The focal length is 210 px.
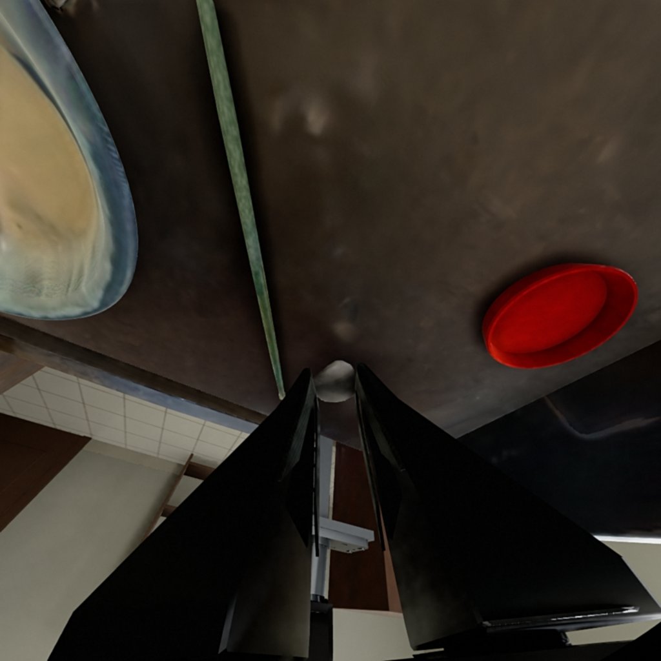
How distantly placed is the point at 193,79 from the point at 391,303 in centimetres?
10.0

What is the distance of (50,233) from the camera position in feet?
0.28

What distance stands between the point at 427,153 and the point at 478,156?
1.6 centimetres

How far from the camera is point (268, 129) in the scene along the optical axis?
6.8 cm

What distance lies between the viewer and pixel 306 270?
0.311 feet

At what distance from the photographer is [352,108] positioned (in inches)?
2.53

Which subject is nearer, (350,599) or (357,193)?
(357,193)

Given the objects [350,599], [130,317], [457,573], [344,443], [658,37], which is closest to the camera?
[457,573]

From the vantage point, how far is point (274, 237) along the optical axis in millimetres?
88

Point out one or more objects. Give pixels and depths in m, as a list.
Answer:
- red saucer (528, 335): 0.103 m
- green rod (234, 162): 0.070 m

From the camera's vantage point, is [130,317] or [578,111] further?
[130,317]

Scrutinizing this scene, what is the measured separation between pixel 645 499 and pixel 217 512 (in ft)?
0.54

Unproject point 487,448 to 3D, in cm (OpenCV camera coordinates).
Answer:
(10.8, 8.1, 14.6)

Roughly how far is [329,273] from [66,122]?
93 millimetres

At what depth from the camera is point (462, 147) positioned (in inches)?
2.66

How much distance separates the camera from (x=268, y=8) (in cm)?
5.5

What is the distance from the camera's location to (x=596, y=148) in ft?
0.21

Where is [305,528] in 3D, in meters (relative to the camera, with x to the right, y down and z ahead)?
(-0.008, 0.065, 0.069)
